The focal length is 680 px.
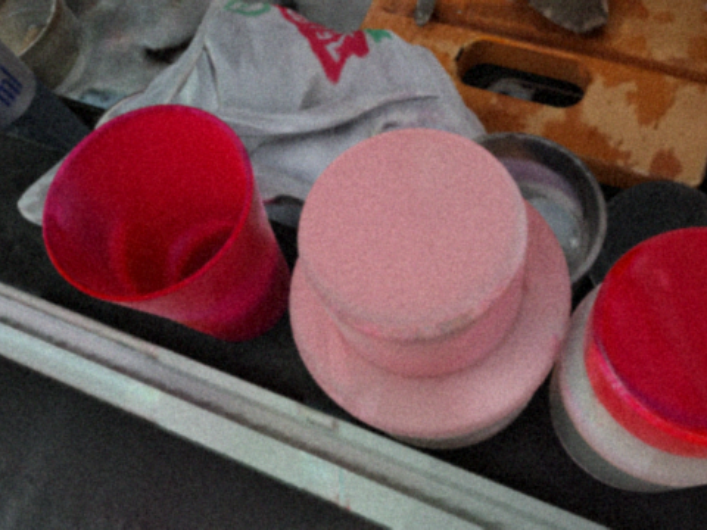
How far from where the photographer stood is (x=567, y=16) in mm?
503

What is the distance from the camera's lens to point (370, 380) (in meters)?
0.201

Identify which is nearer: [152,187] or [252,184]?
[252,184]

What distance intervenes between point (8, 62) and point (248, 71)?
19.8 cm

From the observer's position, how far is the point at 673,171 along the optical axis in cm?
46.9

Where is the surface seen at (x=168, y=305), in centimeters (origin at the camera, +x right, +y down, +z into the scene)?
(-6.0, 1.3, 22.3)

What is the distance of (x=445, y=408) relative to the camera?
19.4cm

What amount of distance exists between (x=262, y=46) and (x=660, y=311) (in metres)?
0.267

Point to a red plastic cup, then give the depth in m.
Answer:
(156,211), 0.276 m

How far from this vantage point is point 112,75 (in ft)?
2.541

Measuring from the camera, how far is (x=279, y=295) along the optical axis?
0.285 meters

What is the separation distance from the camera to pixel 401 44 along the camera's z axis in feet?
1.222

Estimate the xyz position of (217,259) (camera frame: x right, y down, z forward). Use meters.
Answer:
(-0.042, -0.002, 0.212)

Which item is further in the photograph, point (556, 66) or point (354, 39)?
point (556, 66)

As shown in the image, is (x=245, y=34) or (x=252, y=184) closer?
(x=252, y=184)

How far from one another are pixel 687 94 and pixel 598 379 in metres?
0.399

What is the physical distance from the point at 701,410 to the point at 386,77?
0.836 feet

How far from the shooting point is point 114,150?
0.247 m
